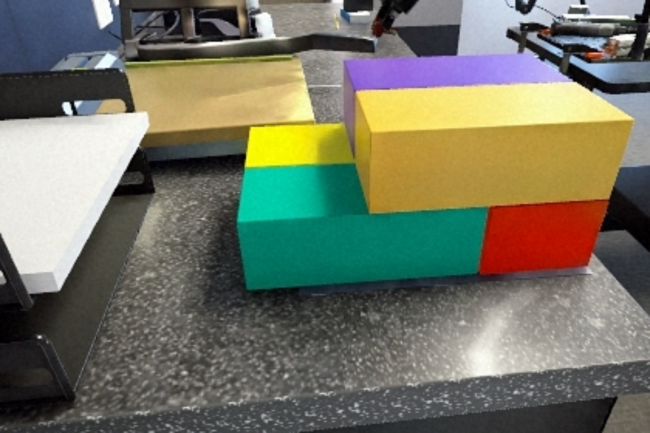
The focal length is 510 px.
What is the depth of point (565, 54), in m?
1.266
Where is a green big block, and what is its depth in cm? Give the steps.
Position in the image: (321, 201)
Endpoints: (238, 229), (487, 216)
Apparent size = sqrt((487 - 238)^2 + (229 - 216)^2) = 249 px
Actual size: about 19.0 cm
Distance from the camera = focal length * actual size / apparent size = 510 * 19.0 / 249 = 38.9 cm
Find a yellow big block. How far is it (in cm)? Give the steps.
Position in the image: (516, 161)
Endpoints: (354, 152), (628, 141)
Apparent size = sqrt((628 - 354)^2 + (152 - 141)^2) = 274 px
Actual size: about 20.0 cm
Distance from the camera = focal length * actual size / apparent size = 510 * 20.0 / 274 = 37.2 cm
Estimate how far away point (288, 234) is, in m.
0.385
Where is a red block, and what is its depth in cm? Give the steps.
Position in the image: (505, 248)
Endpoints: (483, 240), (598, 232)
Apparent size = sqrt((598 - 483)^2 + (240 - 232)^2) = 115 px
Actual size: about 9.6 cm
Distance from the camera = focal length * actual size / apparent size = 510 * 9.6 / 115 = 42.6 cm
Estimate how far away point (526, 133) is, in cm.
35.8
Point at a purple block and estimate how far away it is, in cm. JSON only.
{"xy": [381, 78], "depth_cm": 44.7}
